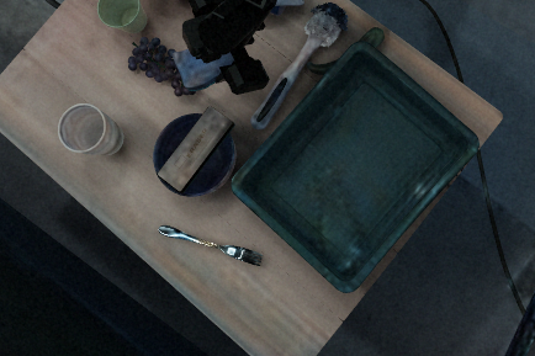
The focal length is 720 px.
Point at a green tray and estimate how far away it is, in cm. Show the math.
Position in the image: (345, 139)
Edge pixels: (286, 242), (422, 87)
Size in pixels = √((422 - 286)² + (242 - 87)²) = 206 px
Physical size ≈ 34.4 cm
Depth = focal length · physical size / size in pixels = 720 · 34.4 / 206 = 120.2 cm
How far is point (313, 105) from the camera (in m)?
1.245
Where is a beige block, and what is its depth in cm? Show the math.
Position in the image: (186, 164)
Edge pixels: (169, 184), (222, 114)
Size in pixels = √((222 - 169)² + (184 - 114)²) = 88 px
Physical size ≈ 14.7 cm
Depth = focal length · physical size / size in pixels = 720 · 14.7 / 88 = 120.3 cm
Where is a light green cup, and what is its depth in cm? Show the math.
Position in the image: (112, 10)
Edge pixels: (97, 9), (142, 9)
Size in pixels = 142 - 97 = 45 px
Physical size ≈ 8.5 cm
Depth = focal length · physical size / size in pixels = 720 · 8.5 / 45 = 136.0 cm
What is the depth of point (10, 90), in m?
1.368
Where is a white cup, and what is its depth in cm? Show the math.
Position in the image: (102, 138)
Edge pixels: (58, 129), (120, 129)
Size in pixels = 120 - 58 = 62 px
Physical size ≈ 10.6 cm
Depth = focal length · physical size / size in pixels = 720 · 10.6 / 62 = 123.1 cm
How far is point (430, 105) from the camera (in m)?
1.202
